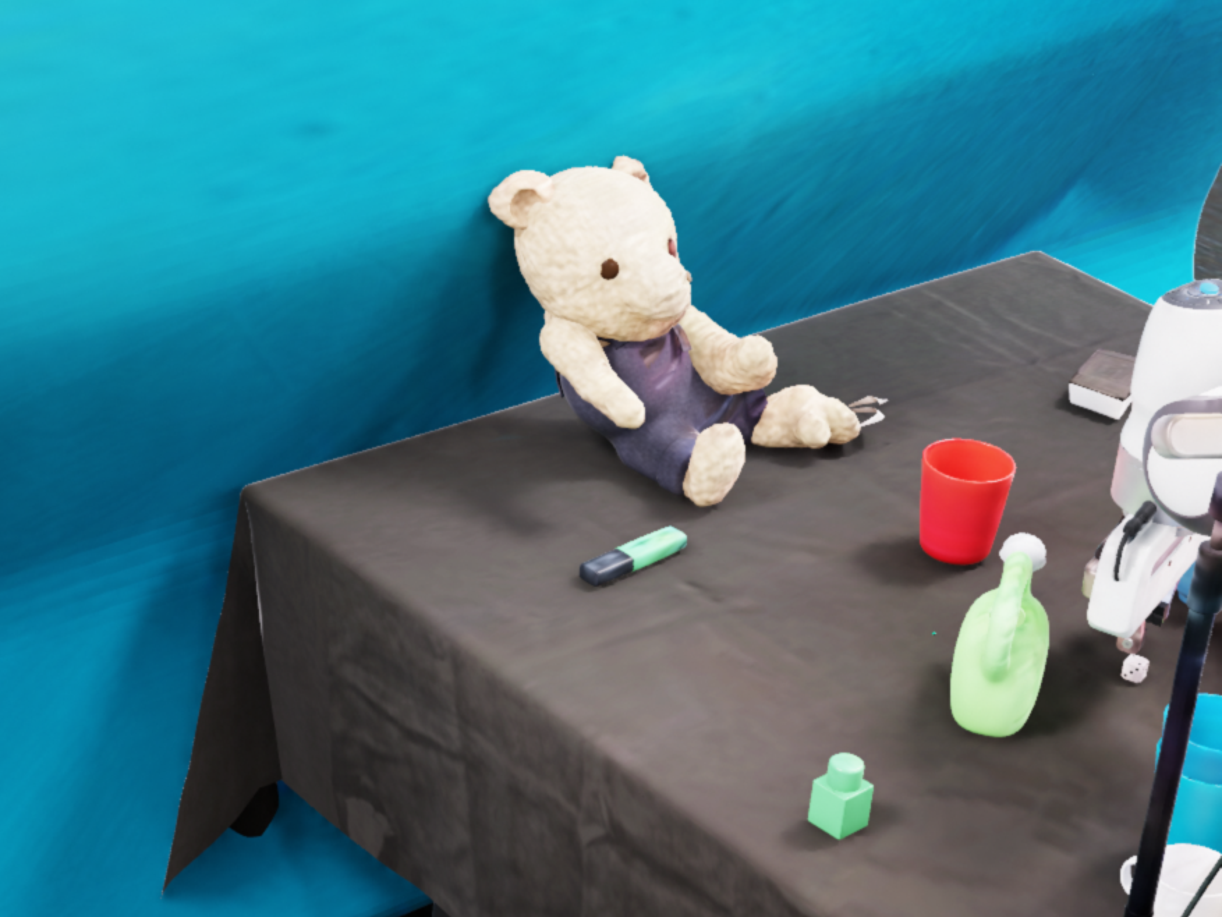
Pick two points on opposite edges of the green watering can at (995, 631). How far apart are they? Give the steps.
Real span ≈ 6.6 cm
Edges: (962, 625), (1048, 643)
Span in pixels = √((1048 − 962)² + (643 − 625)²) = 88 px
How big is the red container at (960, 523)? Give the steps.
Real span ≈ 10.5 cm
Edges: (963, 564), (970, 439)
Span in pixels = √((970 − 963)² + (564 − 439)²) = 125 px
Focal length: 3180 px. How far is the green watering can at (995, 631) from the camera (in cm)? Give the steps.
Distance = focal length × real span / span in pixels = 3180 × 6.6 / 88 = 238.5 cm
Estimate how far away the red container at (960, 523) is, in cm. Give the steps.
Distance = focal length × real span / span in pixels = 3180 × 10.5 / 125 = 267.1 cm
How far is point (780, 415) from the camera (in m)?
2.753
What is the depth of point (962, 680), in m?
2.374
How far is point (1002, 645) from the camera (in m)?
2.330
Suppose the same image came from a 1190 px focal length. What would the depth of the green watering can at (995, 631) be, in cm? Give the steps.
Distance = focal length × real span / span in pixels = 1190 × 6.6 / 88 = 89.2 cm
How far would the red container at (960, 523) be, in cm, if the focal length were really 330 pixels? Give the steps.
Distance = focal length × real span / span in pixels = 330 × 10.5 / 125 = 27.7 cm
